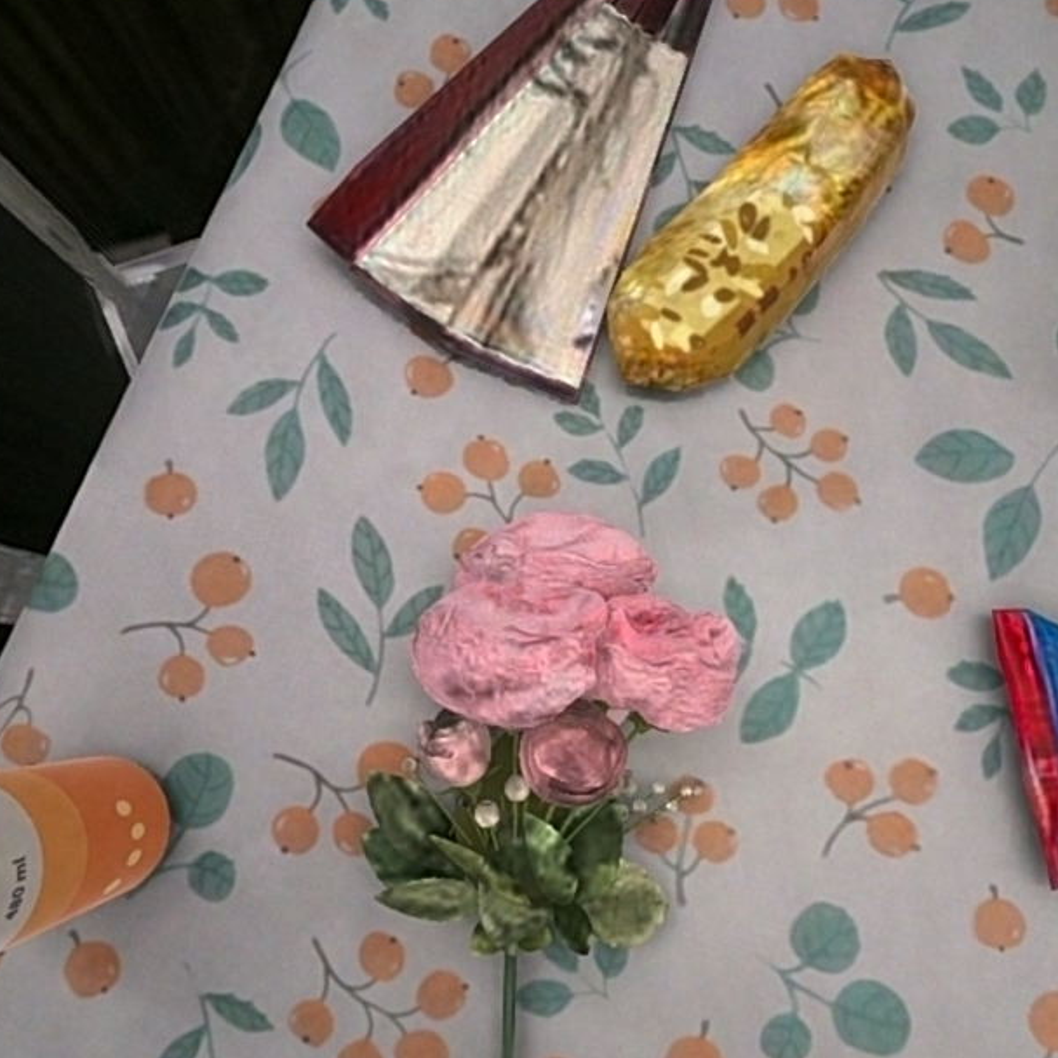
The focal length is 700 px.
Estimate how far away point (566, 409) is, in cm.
34.8
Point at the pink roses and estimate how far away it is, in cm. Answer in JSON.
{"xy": [517, 639], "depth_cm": 21.8}
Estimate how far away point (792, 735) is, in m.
0.331
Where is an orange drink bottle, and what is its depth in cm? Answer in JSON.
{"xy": [54, 839], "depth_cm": 24.4}
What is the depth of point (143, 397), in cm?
35.0
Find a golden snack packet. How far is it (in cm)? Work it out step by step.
Pixel: (726, 310)
Endpoints: (621, 377), (906, 88)
Apparent span = √((906 - 621)² + (377 - 88)²) = 406 px
Actual span ≈ 20.4 cm
Depth = focal length × actual span / apparent span = 700 × 20.4 / 406 = 35.2 cm
